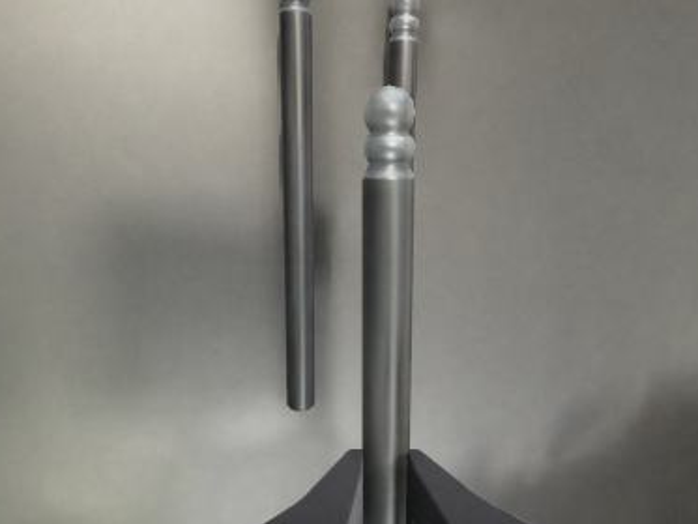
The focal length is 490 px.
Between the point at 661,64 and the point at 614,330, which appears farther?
the point at 614,330

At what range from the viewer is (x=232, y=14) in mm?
147

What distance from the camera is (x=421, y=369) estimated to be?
19.4 centimetres

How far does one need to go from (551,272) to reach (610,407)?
0.256ft

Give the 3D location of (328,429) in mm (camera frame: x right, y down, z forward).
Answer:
(-7, 64, 189)

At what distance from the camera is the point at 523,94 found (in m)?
0.179

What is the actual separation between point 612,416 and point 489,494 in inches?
2.72

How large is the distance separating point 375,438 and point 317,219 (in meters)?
0.090

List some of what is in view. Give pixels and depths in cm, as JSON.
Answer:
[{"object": "metallic rod", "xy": [384, 203], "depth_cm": 8.5}]

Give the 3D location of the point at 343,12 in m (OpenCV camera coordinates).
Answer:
(-0.001, -0.079, 0.156)

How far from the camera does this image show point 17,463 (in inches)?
6.19

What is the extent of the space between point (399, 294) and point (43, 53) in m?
0.119

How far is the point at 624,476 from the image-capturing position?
23.7 cm

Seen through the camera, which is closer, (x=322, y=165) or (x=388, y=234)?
(x=388, y=234)

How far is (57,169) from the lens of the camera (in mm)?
143

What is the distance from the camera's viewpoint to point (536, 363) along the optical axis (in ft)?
0.685

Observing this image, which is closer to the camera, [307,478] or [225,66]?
[225,66]

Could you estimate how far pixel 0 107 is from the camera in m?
0.135
